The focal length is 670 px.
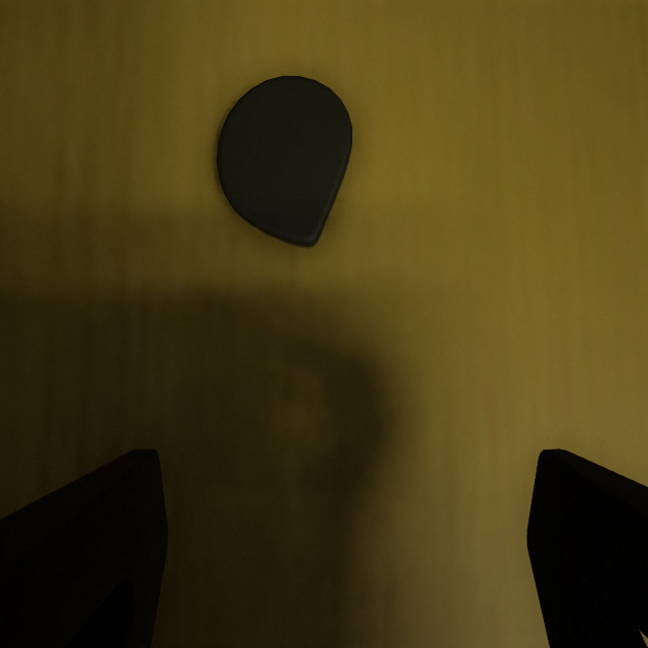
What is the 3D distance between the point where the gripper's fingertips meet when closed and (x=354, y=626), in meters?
0.043

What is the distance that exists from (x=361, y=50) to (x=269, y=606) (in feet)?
0.325

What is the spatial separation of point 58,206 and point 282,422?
0.183 feet

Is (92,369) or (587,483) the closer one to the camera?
(587,483)

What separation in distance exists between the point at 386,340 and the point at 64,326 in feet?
0.186

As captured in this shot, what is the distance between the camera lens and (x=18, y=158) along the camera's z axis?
121 mm

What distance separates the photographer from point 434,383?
0.380ft

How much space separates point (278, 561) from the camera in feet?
0.373

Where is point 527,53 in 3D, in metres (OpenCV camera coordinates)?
(0.037, -0.049, 0.121)

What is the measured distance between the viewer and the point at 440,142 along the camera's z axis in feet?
0.393

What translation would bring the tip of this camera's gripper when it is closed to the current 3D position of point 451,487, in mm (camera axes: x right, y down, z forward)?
(19, 7, 33)

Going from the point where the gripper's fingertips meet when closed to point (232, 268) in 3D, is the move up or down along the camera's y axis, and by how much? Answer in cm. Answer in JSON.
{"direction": "up", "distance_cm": 3.0}

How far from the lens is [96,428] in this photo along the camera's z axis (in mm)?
116

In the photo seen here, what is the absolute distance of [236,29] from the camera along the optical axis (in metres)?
0.123

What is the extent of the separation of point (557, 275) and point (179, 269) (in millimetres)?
66

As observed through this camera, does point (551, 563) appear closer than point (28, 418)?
Yes

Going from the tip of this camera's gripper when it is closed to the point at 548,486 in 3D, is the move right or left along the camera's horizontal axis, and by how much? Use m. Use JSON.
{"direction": "right", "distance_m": 0.022}

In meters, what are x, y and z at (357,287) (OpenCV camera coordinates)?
(0.006, -0.006, 0.118)

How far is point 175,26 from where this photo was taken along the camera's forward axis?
0.403 feet

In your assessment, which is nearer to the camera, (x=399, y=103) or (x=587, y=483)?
(x=587, y=483)

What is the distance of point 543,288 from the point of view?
0.117 meters

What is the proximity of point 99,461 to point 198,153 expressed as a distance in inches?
2.24

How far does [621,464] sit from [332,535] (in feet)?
0.166

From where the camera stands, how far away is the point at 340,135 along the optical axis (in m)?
0.117

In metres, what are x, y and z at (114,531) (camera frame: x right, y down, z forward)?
(-0.019, 0.019, 0.062)
